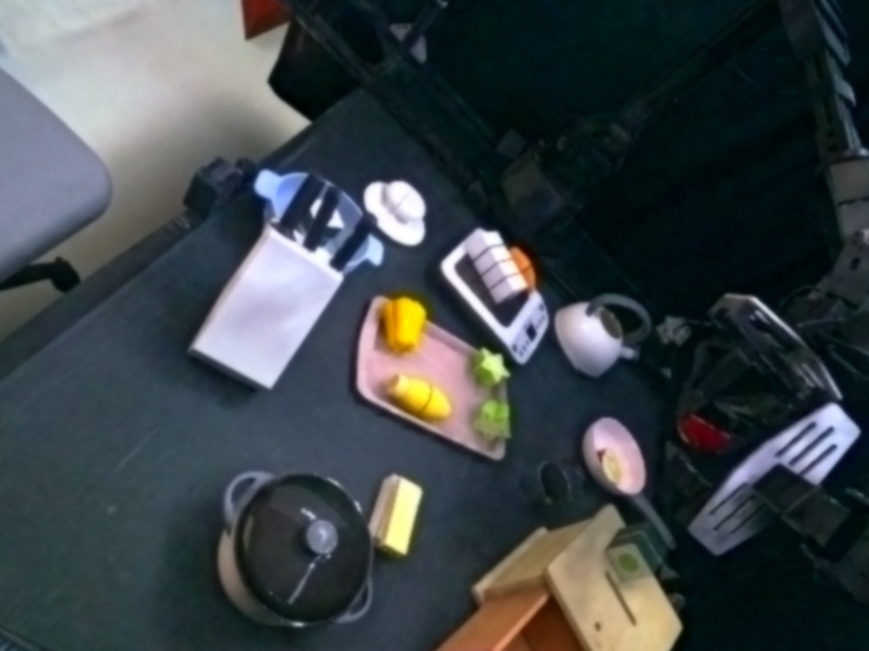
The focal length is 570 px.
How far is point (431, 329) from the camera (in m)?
0.722
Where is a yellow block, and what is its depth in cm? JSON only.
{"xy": [396, 527], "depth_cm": 54.1}
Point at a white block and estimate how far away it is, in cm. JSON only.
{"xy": [280, 281], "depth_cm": 47.0}
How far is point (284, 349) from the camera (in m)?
0.496
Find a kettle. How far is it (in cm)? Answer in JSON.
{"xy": [589, 334], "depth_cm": 87.0}
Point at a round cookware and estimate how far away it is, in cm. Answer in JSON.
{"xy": [326, 544], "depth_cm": 42.9}
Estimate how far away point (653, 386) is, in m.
1.056
